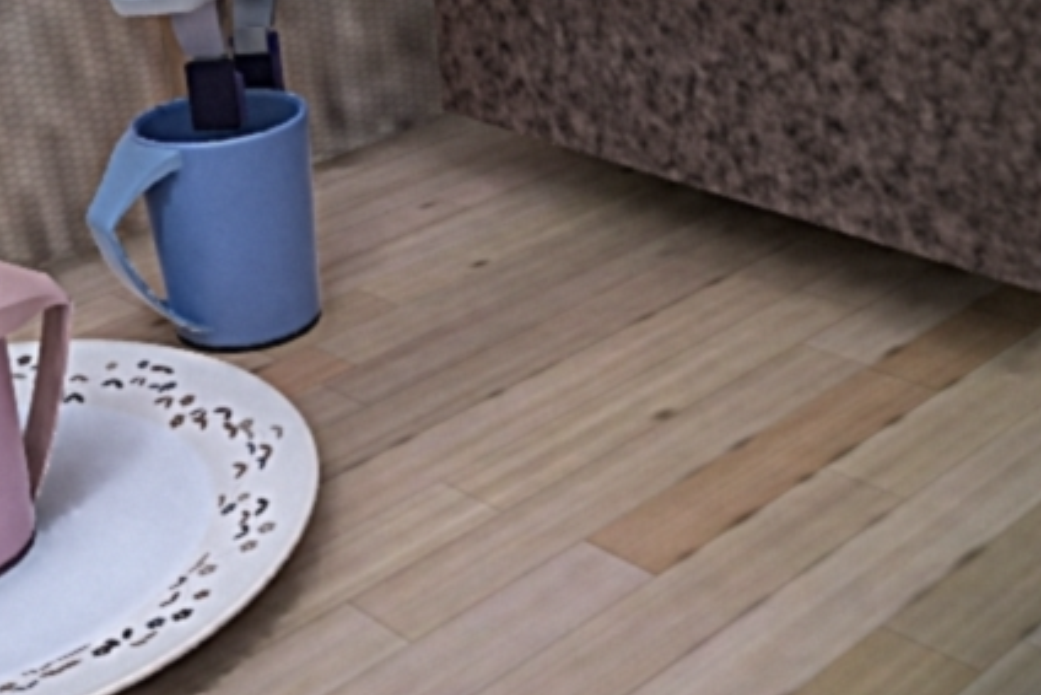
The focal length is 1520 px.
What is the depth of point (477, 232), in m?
0.79
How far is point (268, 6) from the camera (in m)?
0.72
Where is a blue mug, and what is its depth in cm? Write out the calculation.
Position in the image: (232, 291)
Endpoints: (90, 231), (316, 216)
Size in the image = √((316 − 90)² + (231 − 216)²) = 226 px
Real size ≈ 10.0 cm
Depth = focal length × real size ÷ size in the image = 1520 × 10.0 ÷ 226 = 67.3 cm
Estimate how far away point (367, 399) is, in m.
0.63
